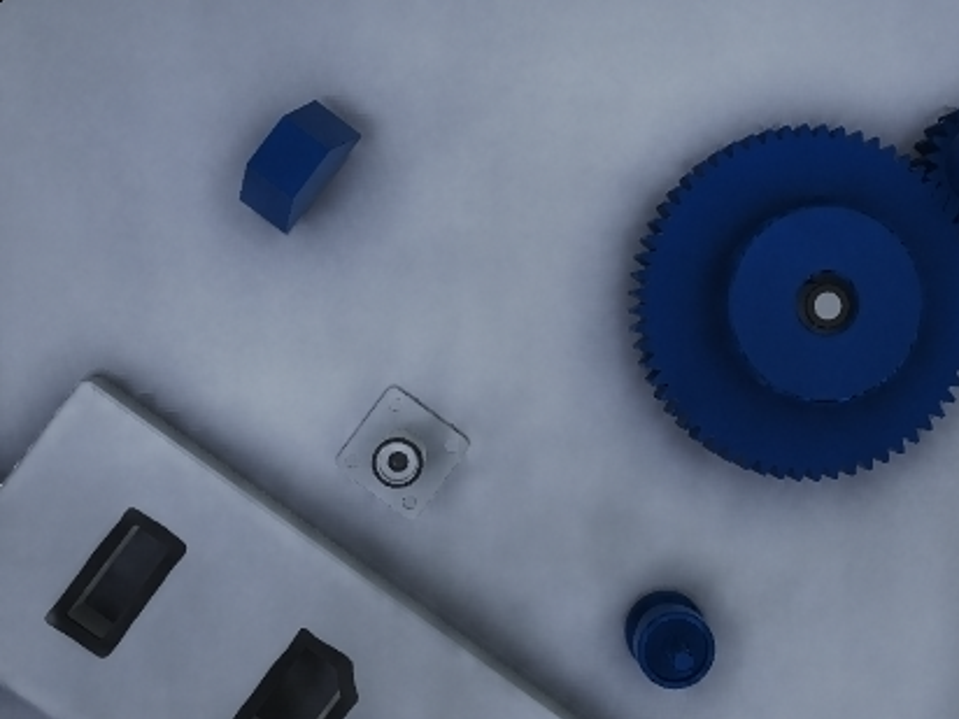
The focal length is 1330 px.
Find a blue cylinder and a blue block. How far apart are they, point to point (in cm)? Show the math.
Blue cylinder: pixel (666, 627), depth ≈ 22.9 cm
Blue block: pixel (306, 133), depth ≈ 20.8 cm
Gap across the image ≈ 9.9 cm
Depth gap = 22.9 - 20.8 = 2.1 cm
Distance = sqrt(gap across the image^2 + depth gap^2) = sqrt(9.9^2 + 2.1^2) = 10.1 cm
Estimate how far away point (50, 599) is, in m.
0.224
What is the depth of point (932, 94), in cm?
24.3
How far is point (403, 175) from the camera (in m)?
0.235
